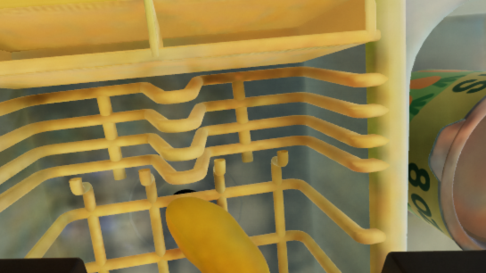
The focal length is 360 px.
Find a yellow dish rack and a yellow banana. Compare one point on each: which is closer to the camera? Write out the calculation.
Yellow dish rack: at (153, 41), depth ≈ 8.6 cm
Yellow banana: at (228, 248), depth ≈ 13.1 cm
Depths: 8.6 < 13.1
Closer to the camera: yellow dish rack
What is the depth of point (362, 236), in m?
0.11
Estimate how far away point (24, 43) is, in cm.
11.0
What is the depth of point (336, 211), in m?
0.12
